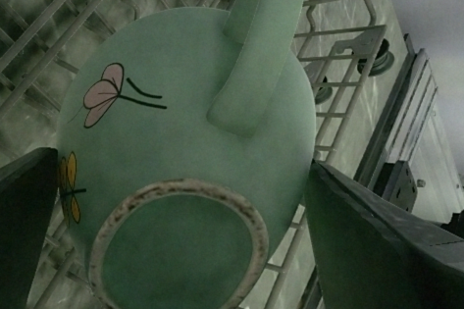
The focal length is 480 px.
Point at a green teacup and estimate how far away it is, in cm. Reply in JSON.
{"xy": [203, 186], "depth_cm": 10.4}
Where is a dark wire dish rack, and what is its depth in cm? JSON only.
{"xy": [371, 61], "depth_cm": 34.8}
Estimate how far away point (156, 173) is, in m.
0.11
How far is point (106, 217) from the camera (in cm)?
11.0
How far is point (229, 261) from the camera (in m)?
0.12
